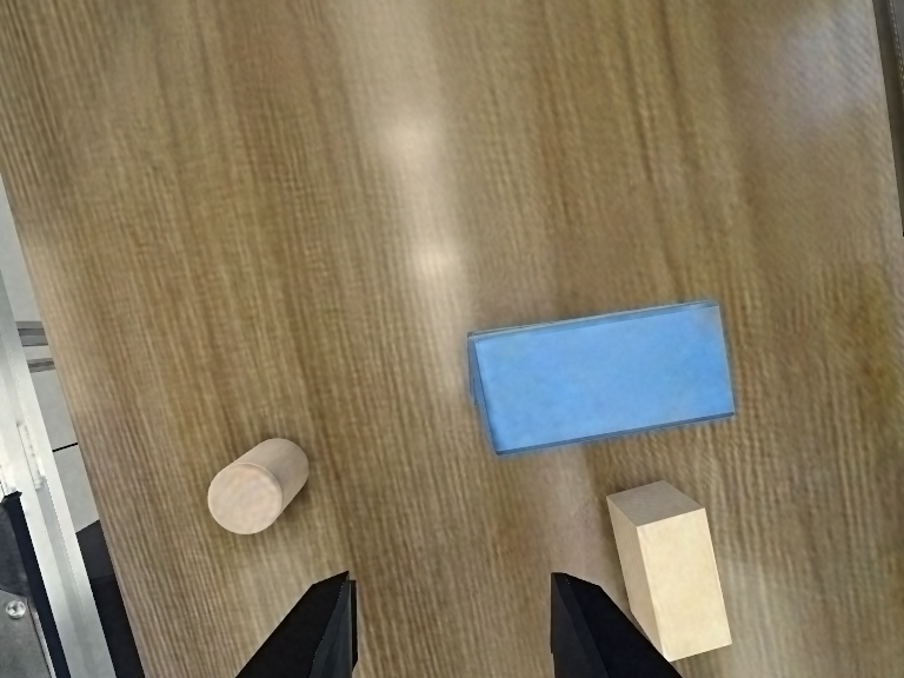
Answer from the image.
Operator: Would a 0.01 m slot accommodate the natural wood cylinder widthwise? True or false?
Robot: false
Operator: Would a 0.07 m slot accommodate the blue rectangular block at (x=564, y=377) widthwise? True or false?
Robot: true
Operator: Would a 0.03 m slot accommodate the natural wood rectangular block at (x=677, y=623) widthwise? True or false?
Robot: false
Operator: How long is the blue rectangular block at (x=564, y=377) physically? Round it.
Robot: 0.06 m
